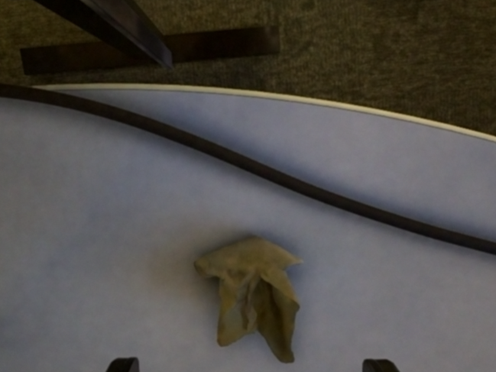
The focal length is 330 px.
Robot, how far forward along the approach axis is the black cable at <85, 108> from your fingertips (cm)?
Roughly 5.3 cm

How does the arm need to move the fingertips, in the gripper frame, to reach the surface at <92, 89> (cm)?
Left 7.0 cm / up 8.7 cm / forward 6.4 cm

Is the surface at <63, 318> less than 16 cm from where the fingers end? (Y/N)
Y

image from the wrist: is it up or down to get on the black cable at <85, 108>
Up

whats the distance to the crumpled paper scrap at <254, 293> from the gripper fingers
Measure in cm.
Roughly 4.6 cm

Exercise: find the lateral displacement from the fingertips to the black cable at <85, 108>. Measure in cm.
Left 6.8 cm

